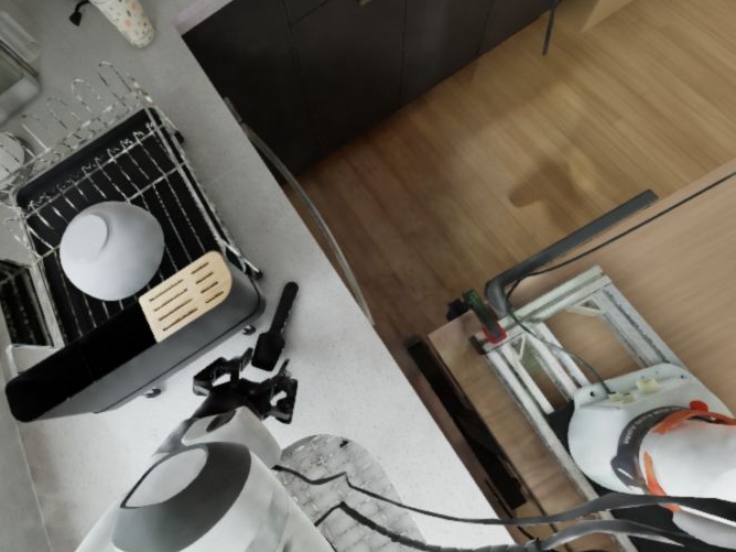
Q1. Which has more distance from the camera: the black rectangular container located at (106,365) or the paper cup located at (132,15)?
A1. paper cup

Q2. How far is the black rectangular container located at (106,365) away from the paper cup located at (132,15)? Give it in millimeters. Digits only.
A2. 728

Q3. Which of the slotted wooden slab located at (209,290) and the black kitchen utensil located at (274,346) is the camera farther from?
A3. black kitchen utensil

